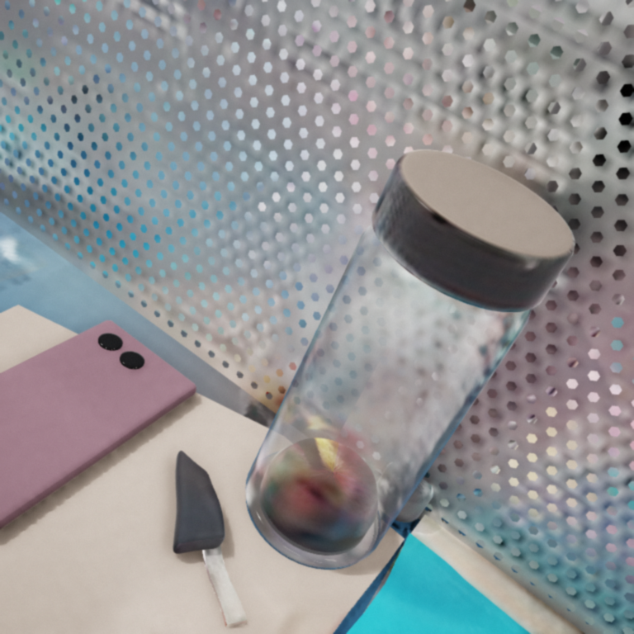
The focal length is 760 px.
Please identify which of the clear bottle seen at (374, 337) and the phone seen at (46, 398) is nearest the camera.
the clear bottle

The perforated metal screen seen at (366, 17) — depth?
about 34.7 centimeters

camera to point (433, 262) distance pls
about 27.7 centimeters

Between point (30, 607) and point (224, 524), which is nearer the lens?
point (30, 607)

